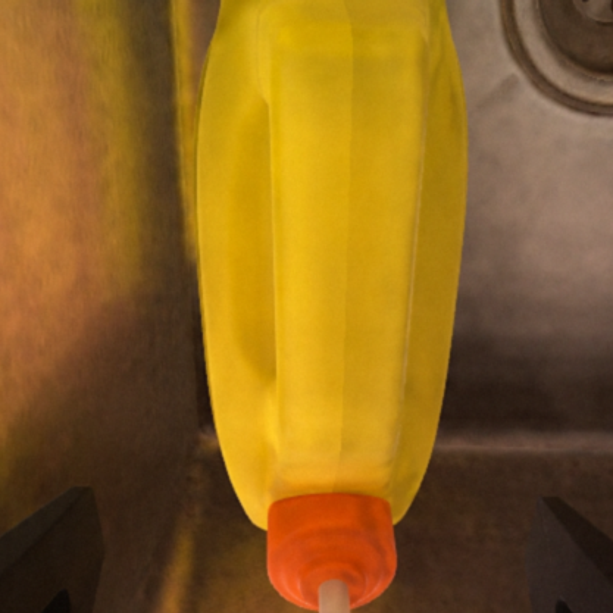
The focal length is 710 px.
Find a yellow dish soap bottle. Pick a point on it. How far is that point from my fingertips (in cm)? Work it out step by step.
Where the fingertips would meet: at (315, 521), depth ≈ 10.9 cm
Yellow dish soap bottle: at (338, 156), depth ≈ 10.4 cm
Ahead = object depth - fingertip depth = 10.4 - 10.9 = -0.5 cm
Right of the fingertips ≈ 0.4 cm
Down from the fingertips ≈ -5.5 cm
Straight-line distance = sqrt(ahead^2 + right^2 + down^2) = sqrt((-0.5)^2 + 0.4^2 + (-5.5)^2) = 5.5 cm
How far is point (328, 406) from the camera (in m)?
0.127
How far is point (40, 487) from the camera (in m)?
0.186
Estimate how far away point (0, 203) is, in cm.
15.6
